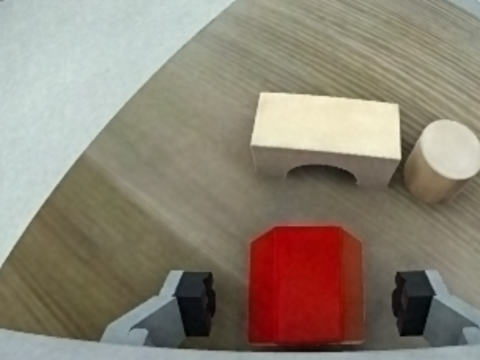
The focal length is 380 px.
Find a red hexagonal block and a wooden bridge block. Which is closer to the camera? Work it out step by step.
Red hexagonal block: at (287, 310), depth ≈ 12.0 cm
Wooden bridge block: at (313, 123), depth ≈ 15.3 cm
Comparison: 12.0 < 15.3
Closer: red hexagonal block
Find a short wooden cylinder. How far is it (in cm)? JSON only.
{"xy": [443, 165], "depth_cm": 14.5}
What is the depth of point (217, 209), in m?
0.170
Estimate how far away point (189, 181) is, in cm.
17.4
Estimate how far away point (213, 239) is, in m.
0.166
